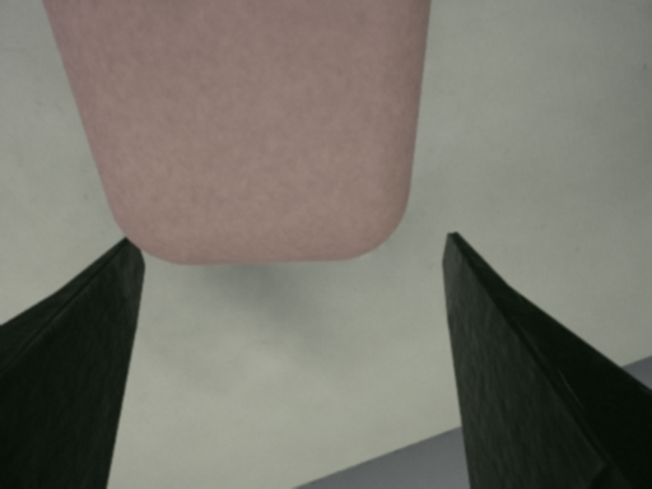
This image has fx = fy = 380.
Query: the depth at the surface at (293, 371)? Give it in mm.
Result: 330 millimetres
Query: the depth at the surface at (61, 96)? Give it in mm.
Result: 212 millimetres
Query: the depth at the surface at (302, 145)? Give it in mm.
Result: 69 millimetres
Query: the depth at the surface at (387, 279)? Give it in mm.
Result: 287 millimetres
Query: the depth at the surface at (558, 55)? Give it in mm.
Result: 215 millimetres
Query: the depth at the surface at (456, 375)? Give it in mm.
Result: 110 millimetres
